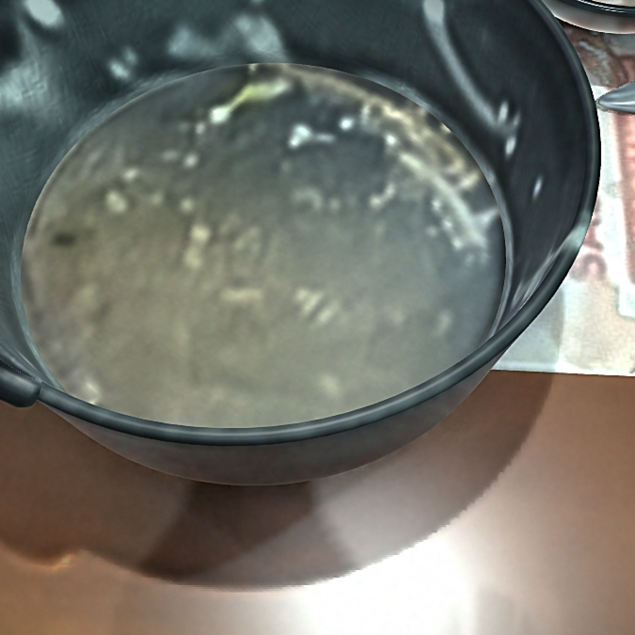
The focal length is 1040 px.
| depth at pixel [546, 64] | 28cm |
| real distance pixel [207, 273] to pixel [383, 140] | 7cm |
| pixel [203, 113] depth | 33cm |
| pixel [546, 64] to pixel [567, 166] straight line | 3cm |
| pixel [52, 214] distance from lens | 32cm |
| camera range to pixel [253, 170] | 32cm |
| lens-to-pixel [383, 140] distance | 33cm |
